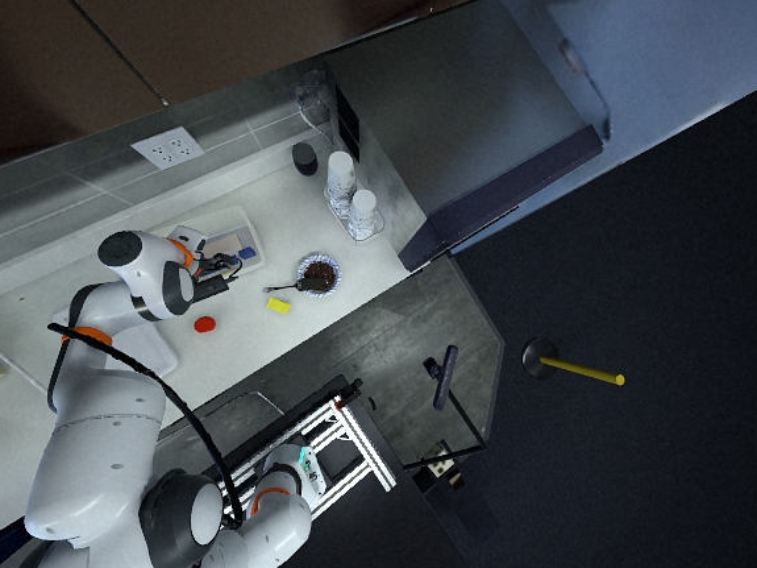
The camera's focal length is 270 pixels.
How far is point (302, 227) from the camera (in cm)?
99.6
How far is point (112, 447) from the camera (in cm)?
34.7
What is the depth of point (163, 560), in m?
0.33
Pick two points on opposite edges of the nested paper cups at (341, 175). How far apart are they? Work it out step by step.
Physical size ≈ 13.1 cm
Edge pixels: (341, 151), (341, 196)
Size in the image = 196 - 151 = 45 px
